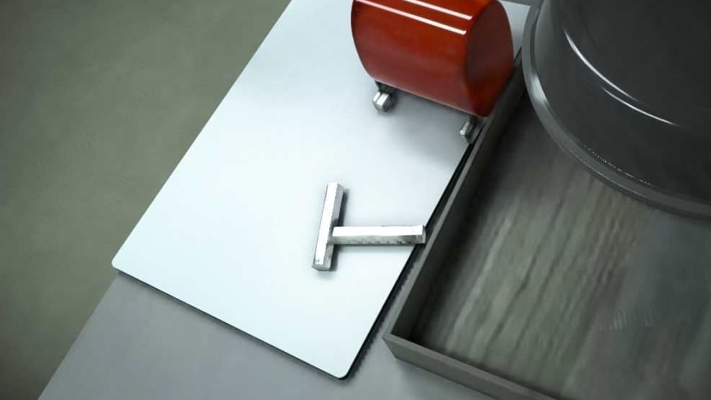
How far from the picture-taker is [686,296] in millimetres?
415

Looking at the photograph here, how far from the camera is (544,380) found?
412 mm

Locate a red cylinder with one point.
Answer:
(448, 47)

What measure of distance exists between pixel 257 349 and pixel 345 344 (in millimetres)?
60

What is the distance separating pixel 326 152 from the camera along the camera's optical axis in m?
0.531

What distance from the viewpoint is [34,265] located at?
176.9 centimetres

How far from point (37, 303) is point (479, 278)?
1501 millimetres

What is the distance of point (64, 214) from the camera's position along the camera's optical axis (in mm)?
1825

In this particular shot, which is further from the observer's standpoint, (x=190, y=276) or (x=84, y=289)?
(x=84, y=289)

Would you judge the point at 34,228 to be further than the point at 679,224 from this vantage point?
Yes

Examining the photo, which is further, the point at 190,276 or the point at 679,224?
the point at 190,276

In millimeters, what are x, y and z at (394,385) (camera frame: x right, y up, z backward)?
(23, -109, -439)

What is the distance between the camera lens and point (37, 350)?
1.643 meters

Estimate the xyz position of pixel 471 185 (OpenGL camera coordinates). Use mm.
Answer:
(73, 9, -471)

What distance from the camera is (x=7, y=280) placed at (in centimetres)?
176.8

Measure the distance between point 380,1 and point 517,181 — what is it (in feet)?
0.468

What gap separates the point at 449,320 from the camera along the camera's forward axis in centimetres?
44.4

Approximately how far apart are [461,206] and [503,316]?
0.073 metres
